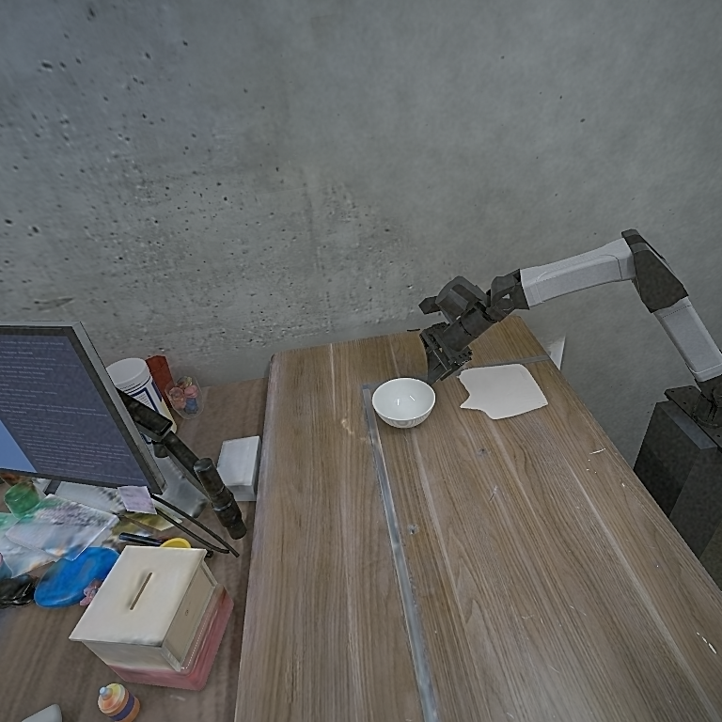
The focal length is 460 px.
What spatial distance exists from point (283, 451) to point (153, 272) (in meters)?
0.587

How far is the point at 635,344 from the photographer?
1482 mm

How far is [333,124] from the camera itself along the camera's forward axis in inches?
40.64

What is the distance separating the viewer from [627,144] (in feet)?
3.659

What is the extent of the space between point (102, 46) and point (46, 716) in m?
1.190

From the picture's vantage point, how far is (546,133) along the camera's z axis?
3.559ft

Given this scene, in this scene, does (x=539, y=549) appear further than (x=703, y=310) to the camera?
No

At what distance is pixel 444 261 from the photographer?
125.2 cm

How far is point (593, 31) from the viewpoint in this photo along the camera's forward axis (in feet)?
3.196

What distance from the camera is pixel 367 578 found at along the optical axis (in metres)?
0.779

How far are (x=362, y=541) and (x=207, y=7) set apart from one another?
1.056 metres

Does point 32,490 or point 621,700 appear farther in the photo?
point 32,490

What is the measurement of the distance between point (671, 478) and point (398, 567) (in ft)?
2.177

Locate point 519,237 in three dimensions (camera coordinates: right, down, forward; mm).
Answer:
(422, -330, 1230)

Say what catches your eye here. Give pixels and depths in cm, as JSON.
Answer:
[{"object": "glue bottle", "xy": [116, 700], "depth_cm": 69.4}, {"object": "white cloth", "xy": [509, 385], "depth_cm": 111.5}, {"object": "blue oval disc", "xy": [86, 567], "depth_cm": 92.8}, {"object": "wooden box", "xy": [131, 617], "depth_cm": 67.9}, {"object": "pink container", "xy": [200, 670], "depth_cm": 73.9}, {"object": "white bowl", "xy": [401, 411], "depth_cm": 108.0}]

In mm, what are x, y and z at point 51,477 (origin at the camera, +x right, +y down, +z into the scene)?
(-662, 248, 986)

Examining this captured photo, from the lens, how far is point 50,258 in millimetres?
1150
